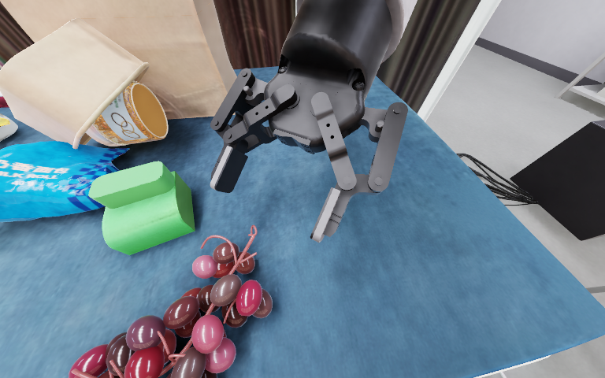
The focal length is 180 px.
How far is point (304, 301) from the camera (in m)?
0.156
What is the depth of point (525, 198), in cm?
106.9
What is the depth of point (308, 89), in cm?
13.4
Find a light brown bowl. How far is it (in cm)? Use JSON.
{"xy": [99, 69], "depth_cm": 17.5}
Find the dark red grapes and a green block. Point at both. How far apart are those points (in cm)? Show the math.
Dark red grapes: pixel (213, 346), depth ≈ 11.0 cm
Green block: pixel (146, 193), depth ≈ 17.3 cm
Offset in the image plane ≈ 13.3 cm
Depth offset = 17.3 - 11.0 = 6.3 cm
Straight-line distance = √(offset in the image plane² + depth offset²) = √(13.3² + 6.3²) = 14.7 cm
